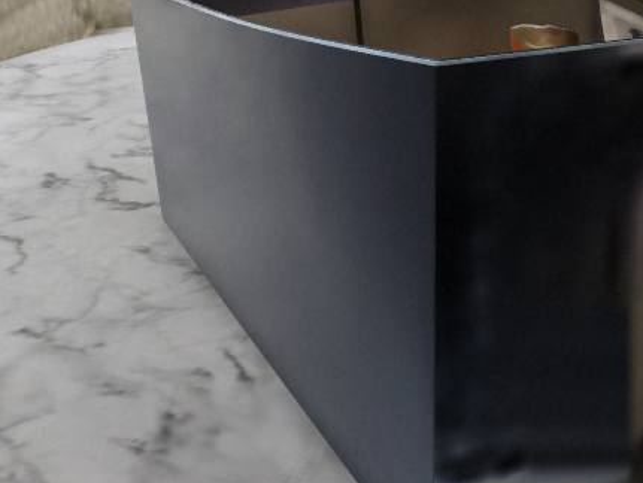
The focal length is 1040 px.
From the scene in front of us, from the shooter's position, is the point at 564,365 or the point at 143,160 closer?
the point at 564,365

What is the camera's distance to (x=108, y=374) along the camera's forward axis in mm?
401

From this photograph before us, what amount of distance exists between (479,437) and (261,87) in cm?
13.1

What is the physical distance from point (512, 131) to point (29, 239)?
1.153 ft

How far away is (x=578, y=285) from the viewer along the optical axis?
10.43 inches

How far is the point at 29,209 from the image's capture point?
57.6 cm

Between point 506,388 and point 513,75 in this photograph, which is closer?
point 513,75

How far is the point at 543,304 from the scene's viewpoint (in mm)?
263

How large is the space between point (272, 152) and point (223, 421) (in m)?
0.098

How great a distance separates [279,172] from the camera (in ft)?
1.084

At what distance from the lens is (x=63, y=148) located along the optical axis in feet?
2.208

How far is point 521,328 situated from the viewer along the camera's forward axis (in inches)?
10.35

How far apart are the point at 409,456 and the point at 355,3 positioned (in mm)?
322

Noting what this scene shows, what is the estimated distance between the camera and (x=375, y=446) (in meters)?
0.302

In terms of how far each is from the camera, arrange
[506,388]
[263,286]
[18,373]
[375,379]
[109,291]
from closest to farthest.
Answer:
[506,388] → [375,379] → [263,286] → [18,373] → [109,291]

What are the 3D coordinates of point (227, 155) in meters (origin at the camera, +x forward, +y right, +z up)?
(0.387, -0.035, 0.032)

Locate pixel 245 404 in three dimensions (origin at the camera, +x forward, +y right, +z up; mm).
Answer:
(372, -27, -59)

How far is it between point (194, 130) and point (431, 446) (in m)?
0.208

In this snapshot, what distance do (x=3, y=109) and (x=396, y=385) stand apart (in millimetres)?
572

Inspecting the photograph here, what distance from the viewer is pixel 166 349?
41.5 cm

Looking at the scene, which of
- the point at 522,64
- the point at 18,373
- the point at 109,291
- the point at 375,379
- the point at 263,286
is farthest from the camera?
the point at 109,291

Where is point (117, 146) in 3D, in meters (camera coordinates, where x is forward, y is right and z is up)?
(0.665, -0.130, 0.060)

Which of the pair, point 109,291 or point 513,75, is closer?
point 513,75
